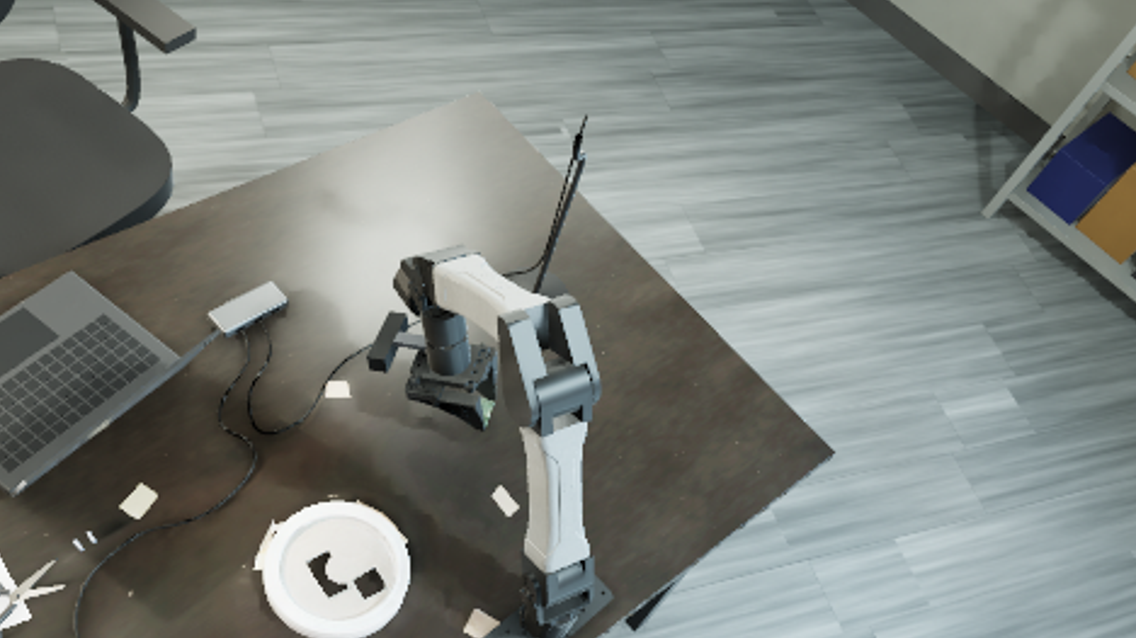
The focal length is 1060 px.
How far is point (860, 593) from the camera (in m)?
2.402
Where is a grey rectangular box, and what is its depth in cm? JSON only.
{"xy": [231, 321], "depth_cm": 150.8}
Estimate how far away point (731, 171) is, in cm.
308.7
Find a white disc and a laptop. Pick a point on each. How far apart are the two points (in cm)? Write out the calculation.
White disc: pixel (338, 619), depth ~ 130.6 cm
Laptop: pixel (74, 382), depth ~ 140.1 cm
Difference in the image plane ~ 47.2 cm
Depth difference = 140.1 - 130.6 = 9.5 cm
Total distance = sqrt(difference in the image plane**2 + depth difference**2) = sqrt(47.2**2 + 9.5**2) = 48.1 cm
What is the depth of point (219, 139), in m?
2.707
